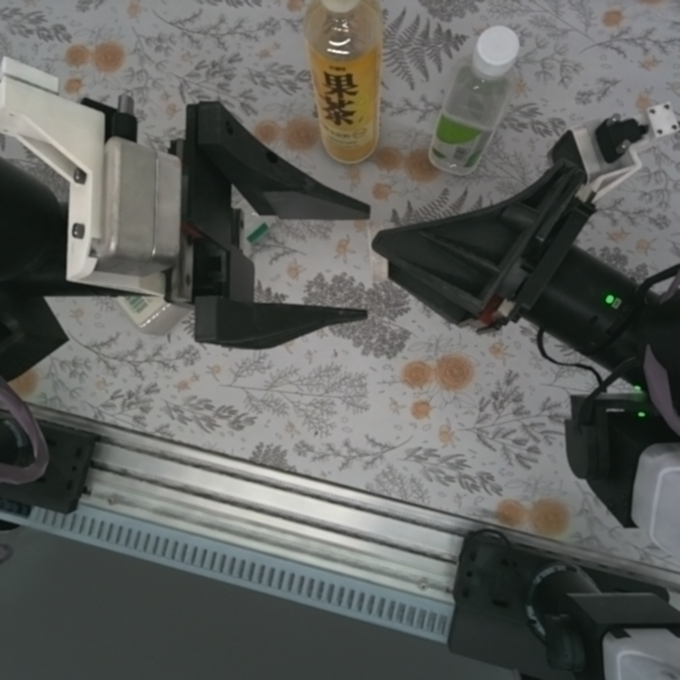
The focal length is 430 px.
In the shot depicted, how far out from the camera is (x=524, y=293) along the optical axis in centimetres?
25.5

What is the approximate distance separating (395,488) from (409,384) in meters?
0.114

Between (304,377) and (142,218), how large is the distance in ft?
1.146

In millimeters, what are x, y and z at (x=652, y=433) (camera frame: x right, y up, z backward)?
(184, -55, -254)

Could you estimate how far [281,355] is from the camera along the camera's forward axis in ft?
1.607

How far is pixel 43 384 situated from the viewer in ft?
1.654

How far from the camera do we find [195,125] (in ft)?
0.674

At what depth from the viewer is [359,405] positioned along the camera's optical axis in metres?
0.480

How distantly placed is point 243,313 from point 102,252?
81 millimetres

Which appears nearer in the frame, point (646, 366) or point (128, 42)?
point (646, 366)

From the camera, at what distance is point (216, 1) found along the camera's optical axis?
1.731ft

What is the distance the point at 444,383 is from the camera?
0.477 m

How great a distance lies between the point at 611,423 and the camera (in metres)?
0.268

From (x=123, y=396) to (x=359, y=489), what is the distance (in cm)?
29.0

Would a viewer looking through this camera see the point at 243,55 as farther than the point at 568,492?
Yes

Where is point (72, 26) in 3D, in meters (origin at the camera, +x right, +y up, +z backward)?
(-0.333, 0.390, -0.537)

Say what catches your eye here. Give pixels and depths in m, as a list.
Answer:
- clear bottle (474, 131): 0.404 m
- white bottle cap (492, 41): 0.335 m

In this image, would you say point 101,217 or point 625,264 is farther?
point 625,264
